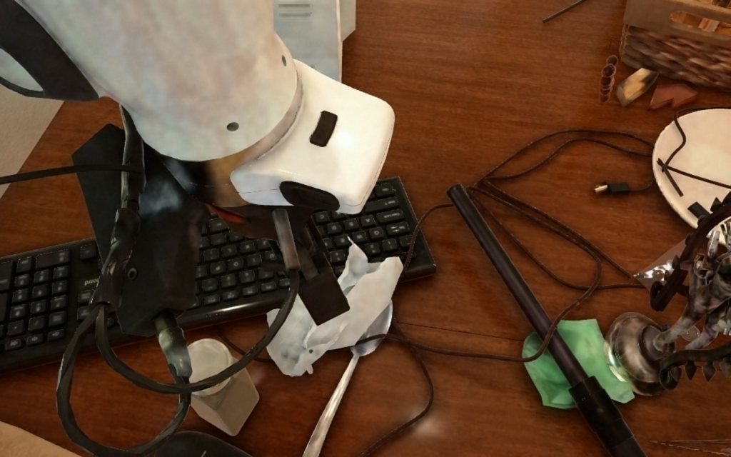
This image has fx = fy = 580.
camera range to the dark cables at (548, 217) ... 0.663 m
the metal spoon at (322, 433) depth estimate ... 0.522 m
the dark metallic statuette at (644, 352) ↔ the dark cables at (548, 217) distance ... 0.182 m
